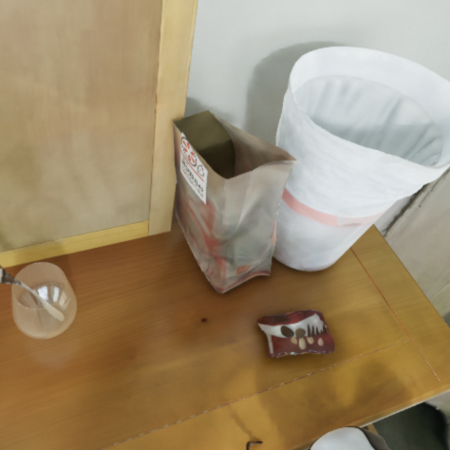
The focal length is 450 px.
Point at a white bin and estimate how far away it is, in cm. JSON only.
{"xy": [406, 140], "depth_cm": 68.4}
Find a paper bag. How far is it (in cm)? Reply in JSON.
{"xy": [219, 213], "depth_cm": 60.3}
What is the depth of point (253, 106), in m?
0.825
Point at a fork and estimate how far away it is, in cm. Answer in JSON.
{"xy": [4, 276], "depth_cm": 59.5}
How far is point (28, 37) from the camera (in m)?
0.482
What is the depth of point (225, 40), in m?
0.689
